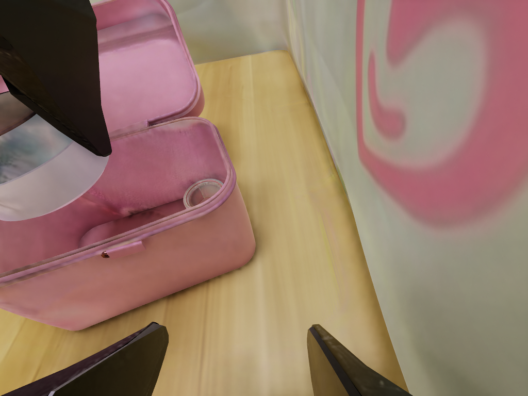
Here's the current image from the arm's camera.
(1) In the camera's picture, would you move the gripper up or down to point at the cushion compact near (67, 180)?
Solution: Up, toward the cushion compact near (67, 180).
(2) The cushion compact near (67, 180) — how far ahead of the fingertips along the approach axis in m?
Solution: 0.063 meters more.
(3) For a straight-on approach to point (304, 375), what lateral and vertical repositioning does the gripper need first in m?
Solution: I'd say 0.041 meters to the right and 0.104 meters down.
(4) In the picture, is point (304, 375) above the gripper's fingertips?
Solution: No.
